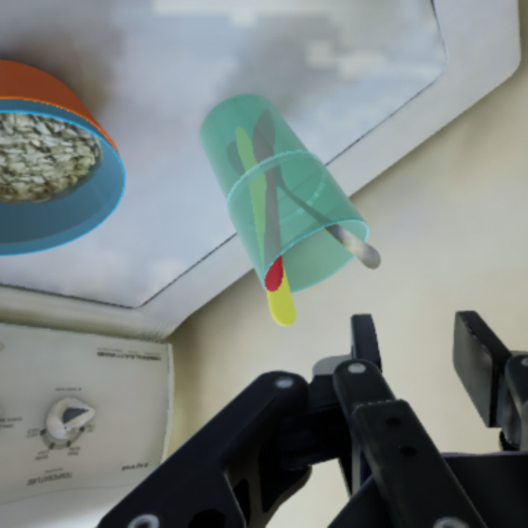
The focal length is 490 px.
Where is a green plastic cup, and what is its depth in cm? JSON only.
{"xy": [255, 189], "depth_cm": 32.9}
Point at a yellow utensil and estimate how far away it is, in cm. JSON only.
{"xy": [282, 314], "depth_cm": 33.1}
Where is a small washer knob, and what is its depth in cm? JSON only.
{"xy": [65, 415], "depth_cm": 47.0}
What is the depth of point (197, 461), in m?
0.092
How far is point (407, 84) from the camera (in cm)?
47.6
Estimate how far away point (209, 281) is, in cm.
60.3
